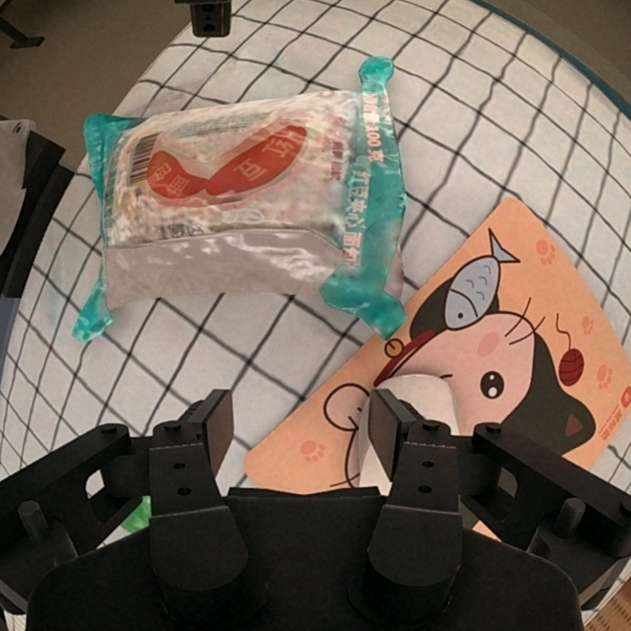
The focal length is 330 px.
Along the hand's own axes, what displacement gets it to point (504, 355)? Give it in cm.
right 12.7 cm, up 1.1 cm, forward 4.9 cm

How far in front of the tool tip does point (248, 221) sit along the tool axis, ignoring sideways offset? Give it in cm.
about 4.3 cm

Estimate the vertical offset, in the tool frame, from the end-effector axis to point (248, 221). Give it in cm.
up 8.5 cm

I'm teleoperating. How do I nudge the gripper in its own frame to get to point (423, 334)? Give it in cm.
right 7.2 cm, up 2.4 cm, forward 5.7 cm

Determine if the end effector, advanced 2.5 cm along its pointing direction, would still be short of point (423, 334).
yes

